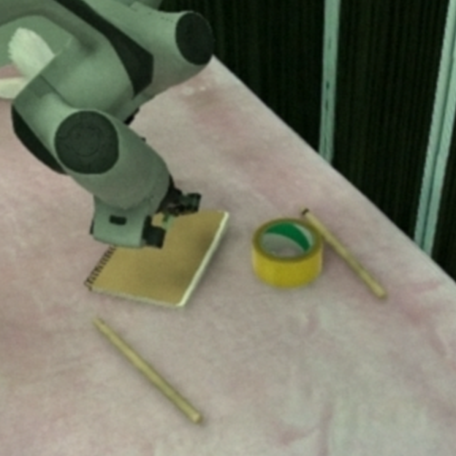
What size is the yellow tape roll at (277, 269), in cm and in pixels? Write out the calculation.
Physical span ≈ 9.8 cm
Opposite edges: (253, 253), (321, 253)
Span in pixels = 321 - 253 = 68 px
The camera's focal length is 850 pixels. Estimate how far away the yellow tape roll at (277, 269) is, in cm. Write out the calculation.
Depth = focal length * physical span / span in pixels = 850 * 9.8 / 68 = 122.5 cm
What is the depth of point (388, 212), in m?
2.04
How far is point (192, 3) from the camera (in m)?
2.14
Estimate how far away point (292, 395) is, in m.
1.08
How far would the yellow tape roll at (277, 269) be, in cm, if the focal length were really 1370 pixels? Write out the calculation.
Depth = focal length * physical span / span in pixels = 1370 * 9.8 / 68 = 197.4 cm
